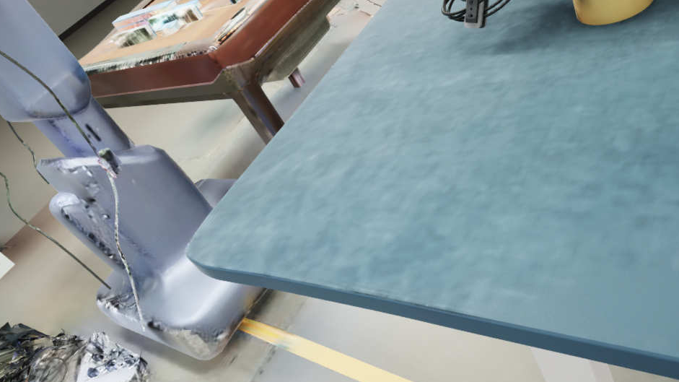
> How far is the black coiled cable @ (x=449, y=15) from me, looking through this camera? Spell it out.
Seventy-two centimetres
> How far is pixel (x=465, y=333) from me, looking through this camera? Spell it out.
One hundred thirty-three centimetres
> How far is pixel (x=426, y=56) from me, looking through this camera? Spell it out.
Seventy-nine centimetres
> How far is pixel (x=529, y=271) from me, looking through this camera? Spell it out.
Forty-five centimetres
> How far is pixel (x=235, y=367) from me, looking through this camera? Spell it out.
One hundred sixty centimetres
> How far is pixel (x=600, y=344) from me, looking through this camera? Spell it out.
Thirty-eight centimetres
